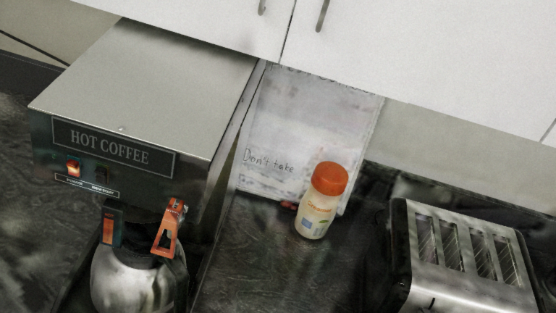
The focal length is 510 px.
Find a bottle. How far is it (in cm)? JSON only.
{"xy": [318, 196], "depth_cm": 104.2}
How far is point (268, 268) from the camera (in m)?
1.032
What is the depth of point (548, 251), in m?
1.271
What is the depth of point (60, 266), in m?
0.923
